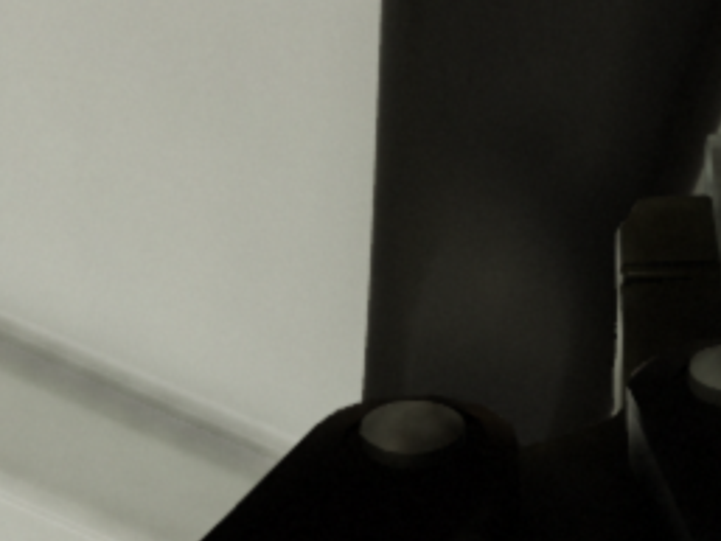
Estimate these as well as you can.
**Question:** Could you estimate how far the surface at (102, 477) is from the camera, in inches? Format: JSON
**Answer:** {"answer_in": 12.1}

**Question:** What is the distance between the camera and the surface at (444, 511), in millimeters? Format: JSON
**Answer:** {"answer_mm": 114}

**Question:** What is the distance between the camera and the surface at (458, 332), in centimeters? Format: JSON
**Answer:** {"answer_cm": 22.9}

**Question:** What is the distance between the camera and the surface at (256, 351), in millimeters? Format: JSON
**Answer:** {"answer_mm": 318}

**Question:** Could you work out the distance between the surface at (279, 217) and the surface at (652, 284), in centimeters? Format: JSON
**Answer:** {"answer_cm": 16.5}

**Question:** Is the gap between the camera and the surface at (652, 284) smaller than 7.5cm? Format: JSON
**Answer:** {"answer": false}

